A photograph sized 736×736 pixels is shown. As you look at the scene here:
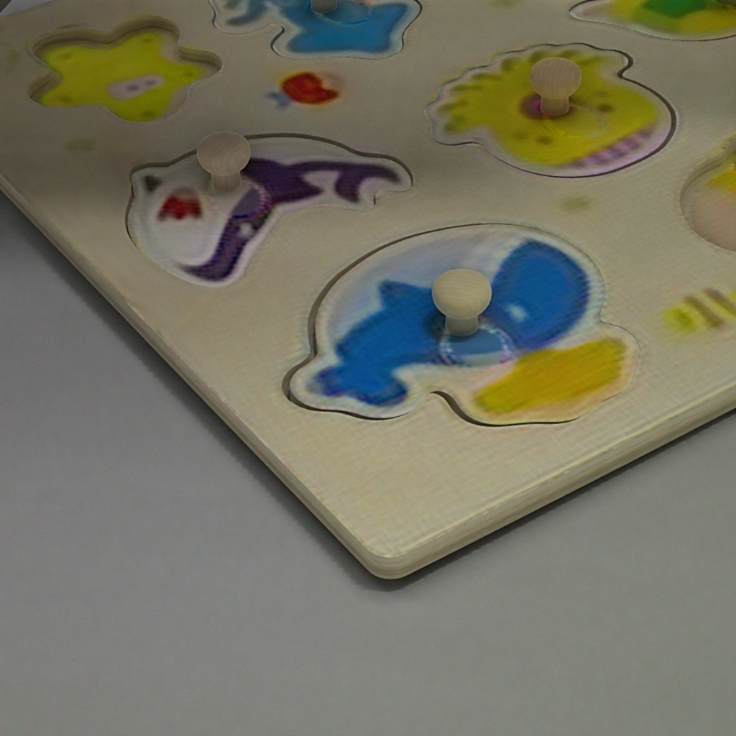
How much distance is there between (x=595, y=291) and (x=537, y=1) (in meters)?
0.12

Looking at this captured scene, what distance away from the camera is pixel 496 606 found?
34.5cm

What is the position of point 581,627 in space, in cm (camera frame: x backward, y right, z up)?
(-34.0, 3.8, -4.6)

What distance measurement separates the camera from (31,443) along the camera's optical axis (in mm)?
385

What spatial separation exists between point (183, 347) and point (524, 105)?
4.54 inches

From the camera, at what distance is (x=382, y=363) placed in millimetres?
385

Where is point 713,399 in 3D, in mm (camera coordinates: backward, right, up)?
(-374, 67, -6)

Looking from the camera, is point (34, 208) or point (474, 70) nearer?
point (34, 208)

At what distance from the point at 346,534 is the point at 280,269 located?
0.08 m

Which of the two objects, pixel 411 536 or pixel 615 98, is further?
pixel 615 98

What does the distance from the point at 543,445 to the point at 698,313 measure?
0.05m

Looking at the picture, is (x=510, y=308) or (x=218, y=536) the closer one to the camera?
(x=218, y=536)

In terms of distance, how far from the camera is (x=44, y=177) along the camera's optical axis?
1.439 ft

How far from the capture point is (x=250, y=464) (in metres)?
0.38

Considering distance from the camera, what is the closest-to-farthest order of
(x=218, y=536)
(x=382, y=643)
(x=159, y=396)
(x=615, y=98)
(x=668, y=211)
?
(x=382, y=643), (x=218, y=536), (x=159, y=396), (x=668, y=211), (x=615, y=98)

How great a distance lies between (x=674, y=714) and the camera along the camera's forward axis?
1.063 ft

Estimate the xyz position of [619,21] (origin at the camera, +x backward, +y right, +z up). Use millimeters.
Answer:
(-485, 63, 87)

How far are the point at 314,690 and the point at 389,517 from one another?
3.6cm

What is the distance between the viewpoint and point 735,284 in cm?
40.1

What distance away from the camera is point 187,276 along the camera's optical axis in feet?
1.34

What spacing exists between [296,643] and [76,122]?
0.548ft

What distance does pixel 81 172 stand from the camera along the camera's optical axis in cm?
44.0

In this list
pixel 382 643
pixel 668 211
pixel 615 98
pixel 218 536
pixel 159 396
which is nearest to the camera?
pixel 382 643
